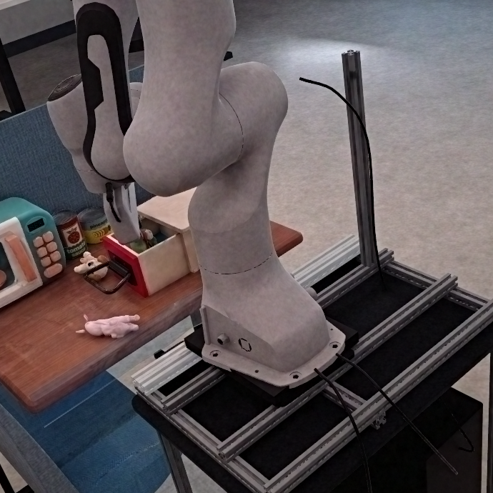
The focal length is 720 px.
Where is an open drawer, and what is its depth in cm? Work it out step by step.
Position in the image: (140, 272)
Edges: (90, 284), (181, 239)
Apparent size = √((181 − 90)² + (284 − 239)²) = 102 px
Physical size ≈ 17.7 cm
Depth = focal length × physical size / apparent size = 720 × 17.7 / 102 = 124.9 cm
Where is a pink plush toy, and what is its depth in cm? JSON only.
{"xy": [116, 326], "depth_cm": 117.0}
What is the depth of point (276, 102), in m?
0.927
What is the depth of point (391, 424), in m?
0.966
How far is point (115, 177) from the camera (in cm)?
103.6
